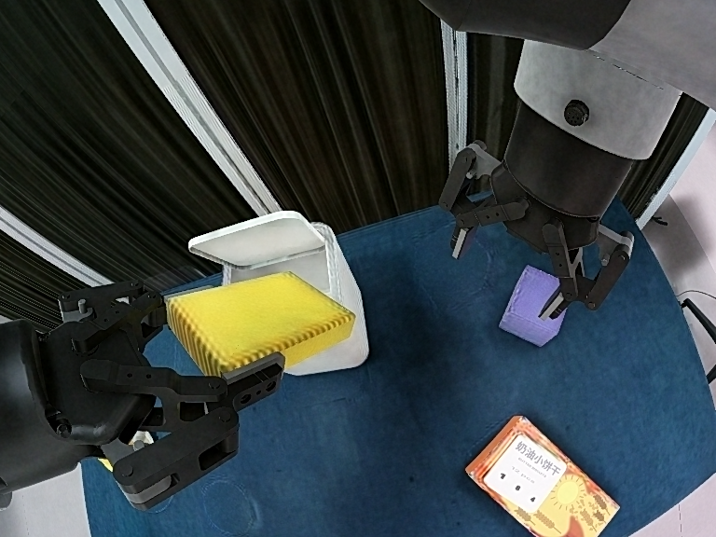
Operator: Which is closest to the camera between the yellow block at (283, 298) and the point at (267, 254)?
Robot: The yellow block at (283, 298)
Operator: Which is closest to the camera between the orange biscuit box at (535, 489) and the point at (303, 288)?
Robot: The point at (303, 288)
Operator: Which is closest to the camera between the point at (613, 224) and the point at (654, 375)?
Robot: The point at (654, 375)
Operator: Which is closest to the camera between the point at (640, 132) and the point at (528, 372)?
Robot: The point at (640, 132)
